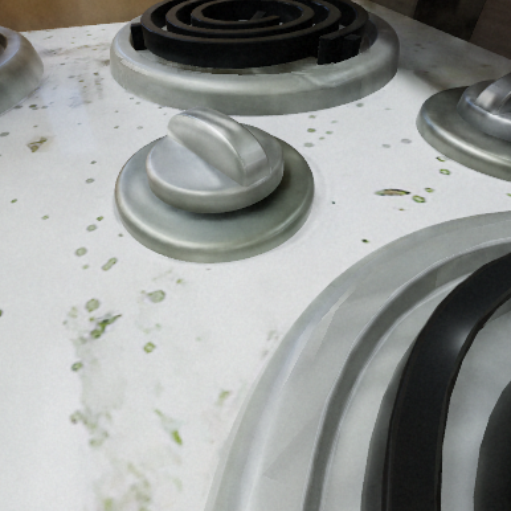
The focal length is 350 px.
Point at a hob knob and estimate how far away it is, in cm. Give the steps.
Location: (215, 154)
Edge pixels: (195, 211), (234, 120)
Span in pixels = sqrt((234 - 195)^2 + (211 - 120)^2) = 99 px
True span: about 2.2 cm
Distance from the camera = focal length * true span / span in pixels = 350 * 2.2 / 99 = 7.8 cm
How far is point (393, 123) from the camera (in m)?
0.117
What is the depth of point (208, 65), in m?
0.136
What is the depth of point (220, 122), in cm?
7.8
